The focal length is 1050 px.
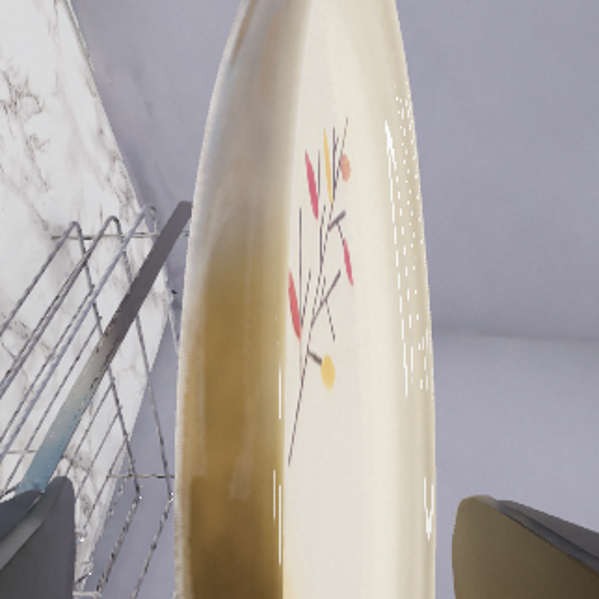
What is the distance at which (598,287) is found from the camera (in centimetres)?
91.1

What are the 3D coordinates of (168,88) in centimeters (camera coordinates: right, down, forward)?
(-10.3, -16.6, 81.4)

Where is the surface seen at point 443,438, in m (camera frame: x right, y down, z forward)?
(0.125, 0.121, 0.935)

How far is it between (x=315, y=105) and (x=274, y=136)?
0.075 meters

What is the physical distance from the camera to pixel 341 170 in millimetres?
220

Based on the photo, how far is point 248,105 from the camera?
12.3cm

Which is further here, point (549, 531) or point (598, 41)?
point (598, 41)

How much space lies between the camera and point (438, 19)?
2.362 ft

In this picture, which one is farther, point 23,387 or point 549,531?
point 23,387

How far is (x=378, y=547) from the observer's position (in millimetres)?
259

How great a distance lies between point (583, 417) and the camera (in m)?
0.931

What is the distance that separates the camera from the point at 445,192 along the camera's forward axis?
2.797ft

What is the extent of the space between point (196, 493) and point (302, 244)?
0.071 meters

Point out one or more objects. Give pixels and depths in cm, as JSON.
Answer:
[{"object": "metal dish rack", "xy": [66, 430], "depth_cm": 51.6}]

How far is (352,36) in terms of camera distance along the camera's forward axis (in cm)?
23.2

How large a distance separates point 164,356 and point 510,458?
337mm

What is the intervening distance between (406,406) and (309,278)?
0.130 m
